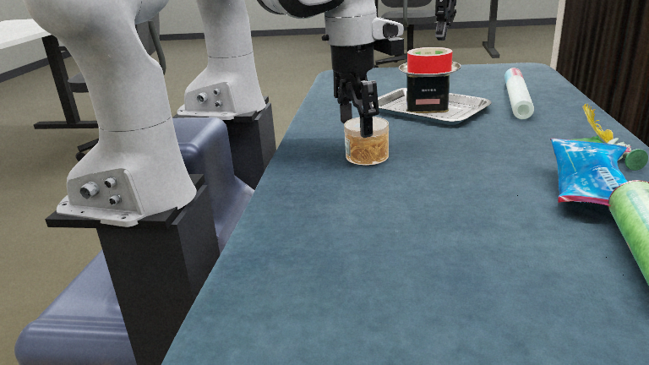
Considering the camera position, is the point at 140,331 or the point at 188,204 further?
the point at 140,331

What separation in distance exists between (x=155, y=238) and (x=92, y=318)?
18.73 inches

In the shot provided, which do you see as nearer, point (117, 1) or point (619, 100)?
point (117, 1)

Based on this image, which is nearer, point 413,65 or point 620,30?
point 413,65

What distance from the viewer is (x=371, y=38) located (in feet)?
2.776

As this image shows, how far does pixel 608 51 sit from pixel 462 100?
723 mm

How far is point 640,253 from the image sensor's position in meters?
0.580

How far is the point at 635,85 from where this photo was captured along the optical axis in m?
1.564

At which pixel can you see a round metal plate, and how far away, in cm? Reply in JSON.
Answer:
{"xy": [454, 68], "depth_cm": 117.0}

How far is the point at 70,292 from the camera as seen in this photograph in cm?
123.7

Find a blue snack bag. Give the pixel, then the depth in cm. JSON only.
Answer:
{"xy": [592, 161], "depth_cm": 77.1}

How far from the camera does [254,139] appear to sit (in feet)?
4.132

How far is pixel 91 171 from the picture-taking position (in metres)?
0.784

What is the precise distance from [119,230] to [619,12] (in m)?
1.563

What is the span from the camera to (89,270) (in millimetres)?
1318

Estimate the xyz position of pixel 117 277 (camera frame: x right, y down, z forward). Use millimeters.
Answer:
(-351, 161, 856)

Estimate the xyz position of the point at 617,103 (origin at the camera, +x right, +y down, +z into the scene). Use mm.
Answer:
(946, -255, 1632)

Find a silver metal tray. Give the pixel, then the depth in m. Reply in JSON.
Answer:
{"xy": [469, 107], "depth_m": 1.204}

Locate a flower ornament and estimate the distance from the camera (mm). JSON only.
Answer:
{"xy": [607, 134], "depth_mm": 932}

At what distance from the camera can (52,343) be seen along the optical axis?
3.544 ft

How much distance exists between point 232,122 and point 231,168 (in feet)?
0.397

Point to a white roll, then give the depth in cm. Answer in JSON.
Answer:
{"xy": [516, 84], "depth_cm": 120.9}
